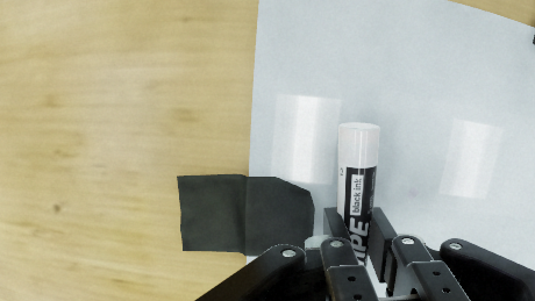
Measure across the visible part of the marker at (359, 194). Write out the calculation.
True span: about 1.7 cm
Edge pixels: (337, 193), (374, 195)
Span in the image = sqrt((374 - 337)^2 + (195 - 193)^2) = 37 px
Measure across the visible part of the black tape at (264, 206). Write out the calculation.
True span: about 7.7 cm
Edge pixels: (180, 215), (314, 215)
Span in the image = 314 - 180 = 134 px
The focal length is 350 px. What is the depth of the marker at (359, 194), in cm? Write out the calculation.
Depth = focal length * true span / span in the image = 350 * 1.7 / 37 = 16.1 cm
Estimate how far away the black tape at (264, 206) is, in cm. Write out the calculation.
Depth = focal length * true span / span in the image = 350 * 7.7 / 134 = 20.1 cm
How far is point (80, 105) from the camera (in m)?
0.172
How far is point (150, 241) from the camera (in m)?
0.203
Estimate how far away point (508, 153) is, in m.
0.176
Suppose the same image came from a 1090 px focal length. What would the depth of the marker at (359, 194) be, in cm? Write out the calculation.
Depth = focal length * true span / span in the image = 1090 * 1.7 / 37 = 50.1 cm
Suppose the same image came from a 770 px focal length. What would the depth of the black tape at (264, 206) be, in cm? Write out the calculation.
Depth = focal length * true span / span in the image = 770 * 7.7 / 134 = 44.2 cm
